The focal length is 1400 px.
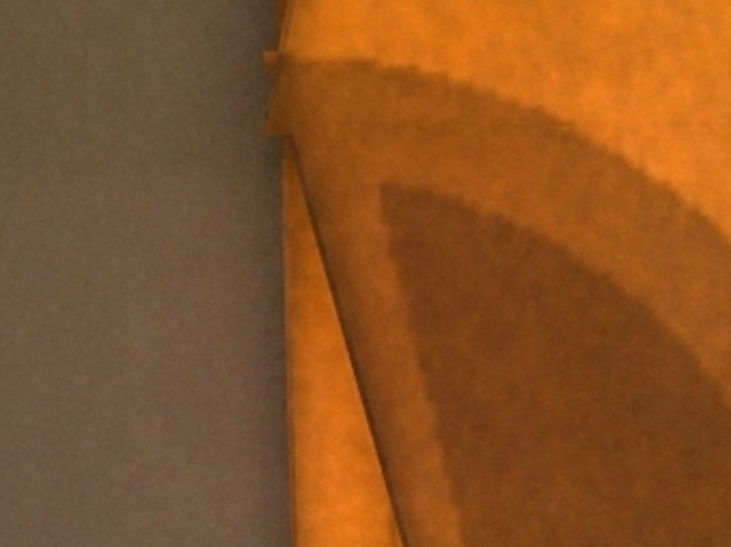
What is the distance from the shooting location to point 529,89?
0.580 ft

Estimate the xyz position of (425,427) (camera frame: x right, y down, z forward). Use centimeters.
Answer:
(0.8, 2.1, 18.7)

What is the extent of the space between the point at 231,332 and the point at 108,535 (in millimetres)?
35

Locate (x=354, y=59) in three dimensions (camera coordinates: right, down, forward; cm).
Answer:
(-0.1, -2.7, 17.8)

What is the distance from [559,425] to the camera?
18.6 centimetres

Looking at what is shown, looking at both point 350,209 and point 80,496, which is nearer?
point 350,209

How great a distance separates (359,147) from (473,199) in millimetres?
16

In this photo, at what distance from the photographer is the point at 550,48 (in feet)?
0.576

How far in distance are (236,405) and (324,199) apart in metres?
0.035

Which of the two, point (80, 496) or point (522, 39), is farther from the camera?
point (80, 496)

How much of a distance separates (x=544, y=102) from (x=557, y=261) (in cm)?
2.1

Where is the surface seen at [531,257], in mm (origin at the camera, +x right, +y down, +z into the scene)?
(22, -2, 182)

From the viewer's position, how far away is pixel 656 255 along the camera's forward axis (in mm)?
181

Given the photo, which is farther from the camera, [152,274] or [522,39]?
[152,274]

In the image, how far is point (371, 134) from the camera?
18.1cm

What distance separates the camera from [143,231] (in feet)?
0.645

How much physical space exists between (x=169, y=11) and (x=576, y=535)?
90 mm

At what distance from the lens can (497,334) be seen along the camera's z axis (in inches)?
7.25

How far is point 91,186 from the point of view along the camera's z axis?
0.644 ft

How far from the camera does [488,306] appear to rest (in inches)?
7.23

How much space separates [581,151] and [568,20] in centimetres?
1.7
